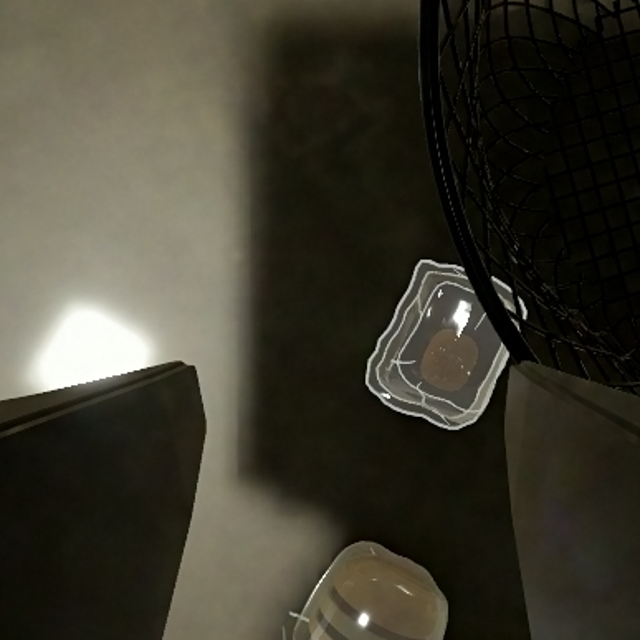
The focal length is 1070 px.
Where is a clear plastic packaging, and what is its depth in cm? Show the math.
Location: (414, 356)
Edge pixels: (392, 320), (499, 374)
Size in the image = sqrt((499 - 392)^2 + (374 - 320)^2) = 120 px
True size ≈ 3.2 cm
Depth = focal length * true size / size in the image = 1070 * 3.2 / 120 = 28.5 cm
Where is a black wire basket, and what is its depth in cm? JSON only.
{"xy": [429, 28], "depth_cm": 16.6}
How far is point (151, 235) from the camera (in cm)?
26.8
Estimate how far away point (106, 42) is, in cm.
26.5
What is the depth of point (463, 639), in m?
0.28
